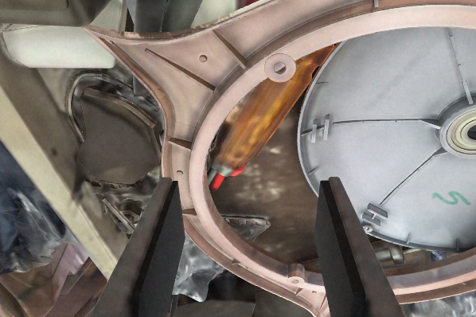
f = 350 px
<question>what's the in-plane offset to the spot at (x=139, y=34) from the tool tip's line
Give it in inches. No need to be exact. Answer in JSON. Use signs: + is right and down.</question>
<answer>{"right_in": -2, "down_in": -2}</answer>
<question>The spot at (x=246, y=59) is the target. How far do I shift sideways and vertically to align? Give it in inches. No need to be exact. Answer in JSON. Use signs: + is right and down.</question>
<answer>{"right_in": 0, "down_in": -2}</answer>
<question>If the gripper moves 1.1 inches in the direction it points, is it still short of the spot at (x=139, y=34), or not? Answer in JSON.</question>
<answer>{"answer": true}</answer>
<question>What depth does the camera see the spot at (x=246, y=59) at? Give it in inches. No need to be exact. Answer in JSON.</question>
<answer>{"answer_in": 6}</answer>
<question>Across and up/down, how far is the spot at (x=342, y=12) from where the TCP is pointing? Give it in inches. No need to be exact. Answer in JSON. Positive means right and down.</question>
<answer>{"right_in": 1, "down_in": -3}</answer>
